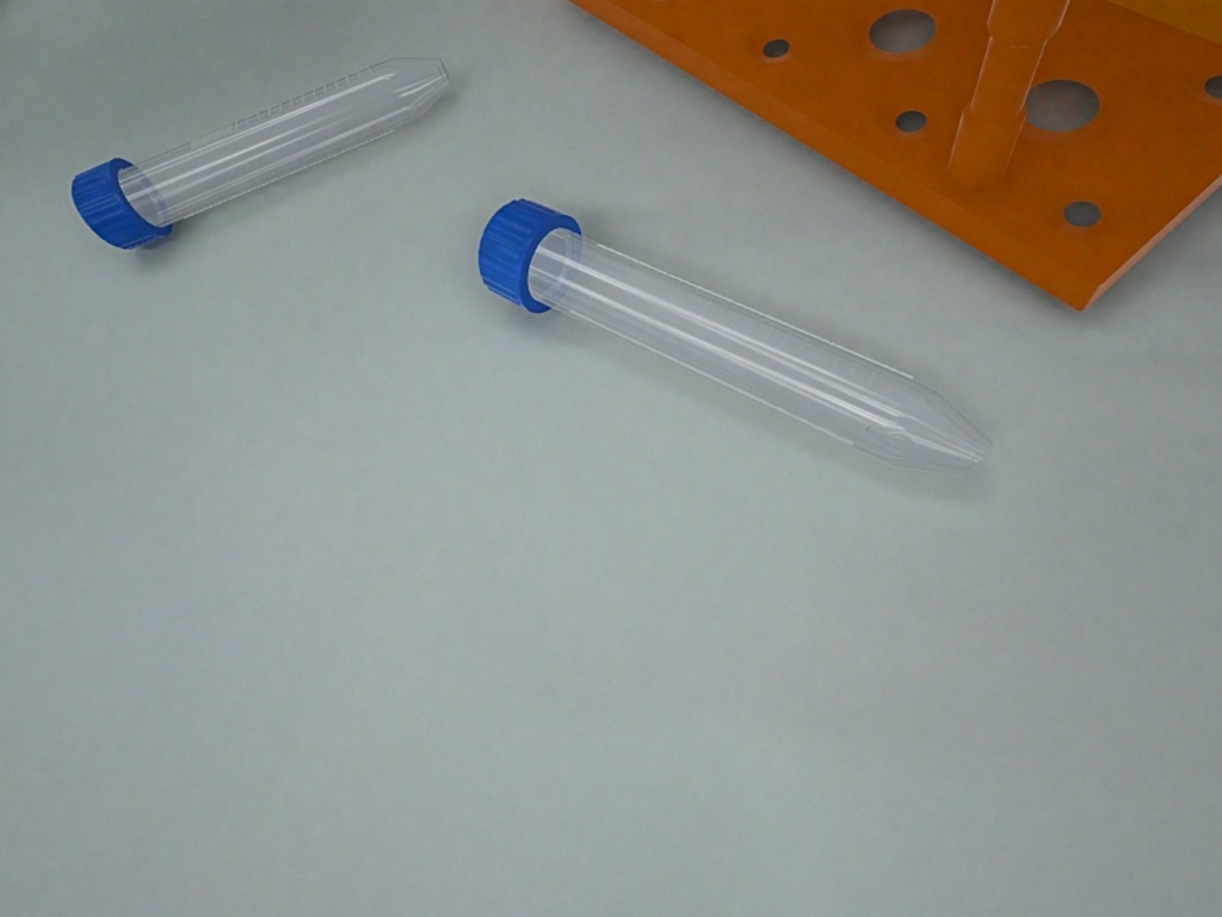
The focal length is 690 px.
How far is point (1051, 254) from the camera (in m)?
0.12
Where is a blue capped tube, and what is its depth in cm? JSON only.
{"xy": [872, 420], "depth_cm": 11.3}
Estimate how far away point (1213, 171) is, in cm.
12.0
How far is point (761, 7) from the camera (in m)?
0.16
